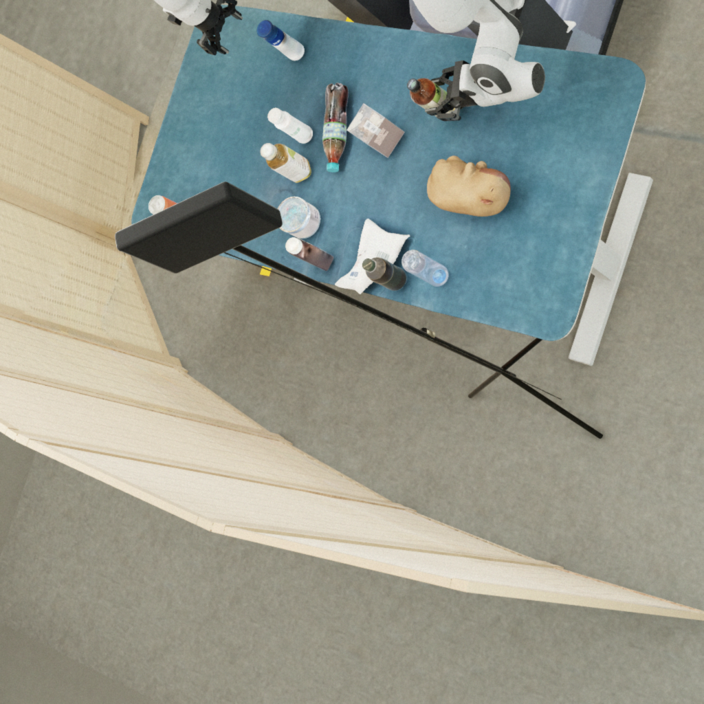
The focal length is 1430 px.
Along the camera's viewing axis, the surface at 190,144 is 4.1 metres out.
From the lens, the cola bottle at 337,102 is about 3.8 metres away.
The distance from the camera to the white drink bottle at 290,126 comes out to 3.8 metres.
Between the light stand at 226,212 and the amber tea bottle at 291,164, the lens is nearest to the light stand.
